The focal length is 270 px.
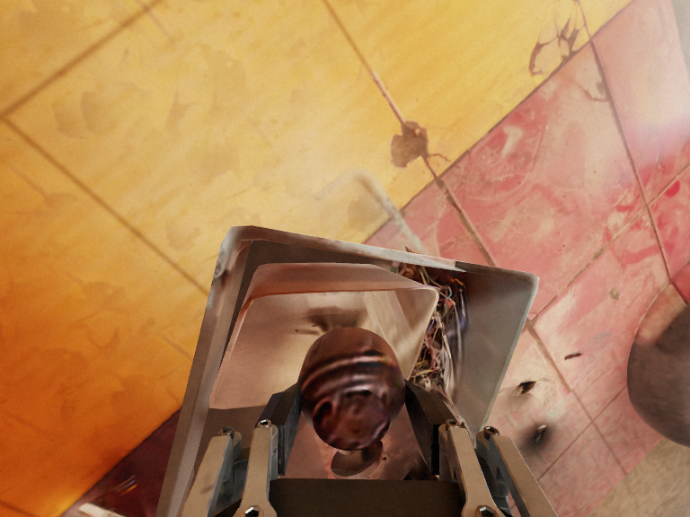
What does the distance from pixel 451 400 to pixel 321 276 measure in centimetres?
21.4

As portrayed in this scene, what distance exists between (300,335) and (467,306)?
192 millimetres

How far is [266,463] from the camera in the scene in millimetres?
76

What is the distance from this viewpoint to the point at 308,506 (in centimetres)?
7.0

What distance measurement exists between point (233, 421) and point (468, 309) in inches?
11.81

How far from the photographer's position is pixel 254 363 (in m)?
0.234

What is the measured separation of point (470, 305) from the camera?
30.6 centimetres

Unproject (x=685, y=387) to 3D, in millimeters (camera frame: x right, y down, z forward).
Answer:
(556, 211, 438)

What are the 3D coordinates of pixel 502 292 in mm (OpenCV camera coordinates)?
(162, 35, 274)

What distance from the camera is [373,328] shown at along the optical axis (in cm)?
27.7

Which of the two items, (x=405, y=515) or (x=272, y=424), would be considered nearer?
(x=405, y=515)

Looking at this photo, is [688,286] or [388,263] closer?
[388,263]

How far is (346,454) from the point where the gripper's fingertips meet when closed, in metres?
0.237

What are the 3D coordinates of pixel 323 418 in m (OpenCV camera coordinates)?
(-0.011, 0.081, 0.136)

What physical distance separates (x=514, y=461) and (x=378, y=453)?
0.339m

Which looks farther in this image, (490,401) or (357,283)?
(490,401)

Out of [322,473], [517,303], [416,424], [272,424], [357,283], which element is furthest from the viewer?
[322,473]

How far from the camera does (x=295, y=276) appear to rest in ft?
0.741

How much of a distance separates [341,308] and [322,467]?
0.171 meters

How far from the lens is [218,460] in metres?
0.078

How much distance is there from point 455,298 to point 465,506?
0.910ft

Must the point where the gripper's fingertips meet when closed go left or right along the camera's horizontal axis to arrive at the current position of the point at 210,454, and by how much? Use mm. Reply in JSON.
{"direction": "left", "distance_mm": 45}

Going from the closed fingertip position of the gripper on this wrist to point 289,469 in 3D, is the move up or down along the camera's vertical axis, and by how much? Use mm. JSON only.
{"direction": "down", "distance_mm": 144}

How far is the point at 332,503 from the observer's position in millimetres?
71

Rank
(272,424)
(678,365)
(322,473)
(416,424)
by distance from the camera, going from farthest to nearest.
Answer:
(678,365) > (322,473) > (416,424) > (272,424)

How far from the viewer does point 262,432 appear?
0.090m

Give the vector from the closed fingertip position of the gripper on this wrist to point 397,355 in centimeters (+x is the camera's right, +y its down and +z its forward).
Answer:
(4.1, 0.7, 6.4)
